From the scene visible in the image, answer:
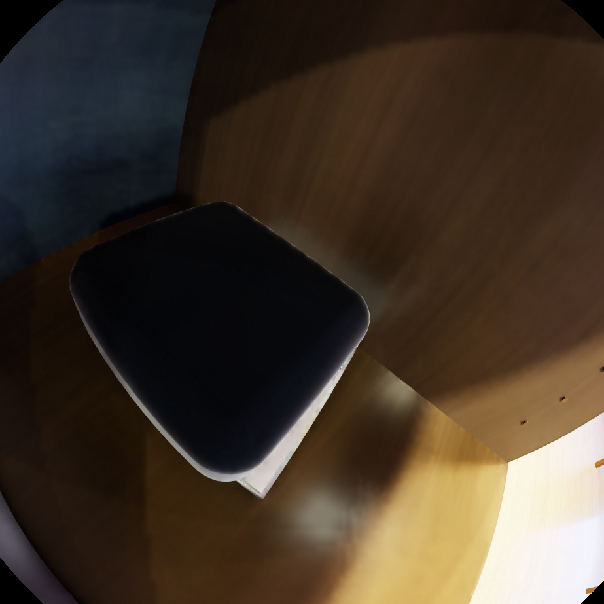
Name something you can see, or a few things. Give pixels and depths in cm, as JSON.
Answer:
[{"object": "black rounded case", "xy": [197, 353], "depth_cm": 6.7}]

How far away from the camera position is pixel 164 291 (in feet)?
0.251

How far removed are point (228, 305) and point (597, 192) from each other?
0.153 m

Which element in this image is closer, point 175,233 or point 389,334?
point 175,233

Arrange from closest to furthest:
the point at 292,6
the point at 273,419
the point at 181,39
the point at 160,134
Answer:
the point at 273,419
the point at 292,6
the point at 181,39
the point at 160,134

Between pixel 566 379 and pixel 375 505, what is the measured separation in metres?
0.126

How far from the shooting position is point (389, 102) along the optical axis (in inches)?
3.82

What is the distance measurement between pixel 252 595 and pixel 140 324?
11.6 cm

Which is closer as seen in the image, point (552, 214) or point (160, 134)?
point (552, 214)

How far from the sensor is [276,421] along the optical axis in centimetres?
6.5

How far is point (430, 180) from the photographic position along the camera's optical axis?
0.106 metres

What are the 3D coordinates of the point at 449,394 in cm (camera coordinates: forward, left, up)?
(15.1, -9.4, -5.9)

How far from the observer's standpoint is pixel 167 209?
215mm

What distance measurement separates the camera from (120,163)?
15.3cm

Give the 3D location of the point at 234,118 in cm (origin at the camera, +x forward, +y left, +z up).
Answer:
(14.6, 4.4, 11.9)

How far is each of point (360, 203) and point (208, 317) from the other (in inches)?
3.78

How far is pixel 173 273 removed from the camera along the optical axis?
0.270ft

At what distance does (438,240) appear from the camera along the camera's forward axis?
0.383ft
